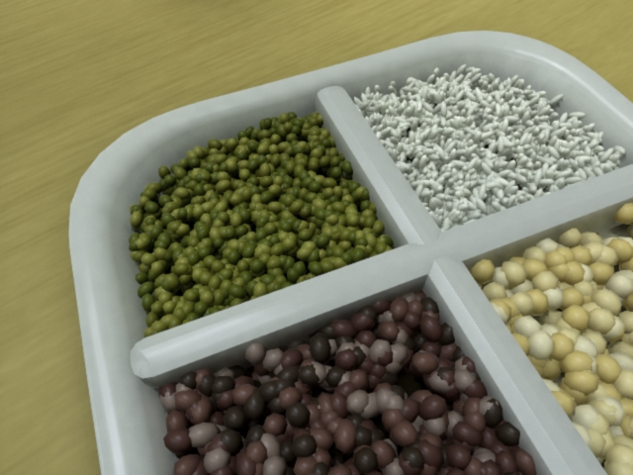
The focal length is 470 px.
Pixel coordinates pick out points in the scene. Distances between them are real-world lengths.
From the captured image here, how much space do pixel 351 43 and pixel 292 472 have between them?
175 millimetres

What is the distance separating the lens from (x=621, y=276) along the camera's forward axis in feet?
0.378

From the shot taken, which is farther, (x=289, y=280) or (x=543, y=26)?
(x=543, y=26)

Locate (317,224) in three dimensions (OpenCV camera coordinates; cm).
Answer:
(0.0, -0.4, 13.0)

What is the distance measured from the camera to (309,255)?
122 mm

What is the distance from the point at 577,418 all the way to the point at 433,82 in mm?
116

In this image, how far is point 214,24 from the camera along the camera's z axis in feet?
0.711

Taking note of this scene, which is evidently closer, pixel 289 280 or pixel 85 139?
pixel 289 280

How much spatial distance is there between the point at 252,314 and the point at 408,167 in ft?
0.215

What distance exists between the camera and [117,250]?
0.397 ft

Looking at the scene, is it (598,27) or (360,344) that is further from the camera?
(598,27)

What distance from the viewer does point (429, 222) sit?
0.122 m

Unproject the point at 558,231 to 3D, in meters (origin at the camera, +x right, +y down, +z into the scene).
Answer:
(0.063, -0.002, 0.123)

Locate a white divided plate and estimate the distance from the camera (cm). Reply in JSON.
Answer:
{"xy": [95, 248], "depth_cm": 11.8}

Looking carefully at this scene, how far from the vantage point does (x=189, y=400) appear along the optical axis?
0.100 m

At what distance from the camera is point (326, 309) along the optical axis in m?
0.109

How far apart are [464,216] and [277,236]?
0.172 feet

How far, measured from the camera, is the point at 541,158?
143mm
